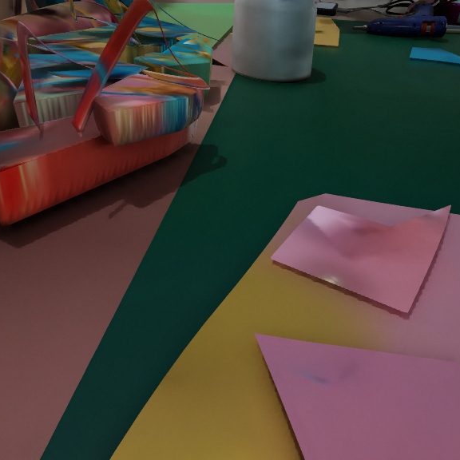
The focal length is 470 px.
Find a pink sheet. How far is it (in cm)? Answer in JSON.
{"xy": [315, 243], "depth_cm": 21.6}
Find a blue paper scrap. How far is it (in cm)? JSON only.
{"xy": [414, 53], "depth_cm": 57.5}
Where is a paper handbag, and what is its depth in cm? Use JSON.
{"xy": [25, 172], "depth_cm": 21.3}
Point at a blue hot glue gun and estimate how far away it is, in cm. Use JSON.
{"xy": [417, 26], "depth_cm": 65.4}
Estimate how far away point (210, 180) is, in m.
0.278
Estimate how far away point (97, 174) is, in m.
0.249
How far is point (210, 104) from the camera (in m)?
0.395
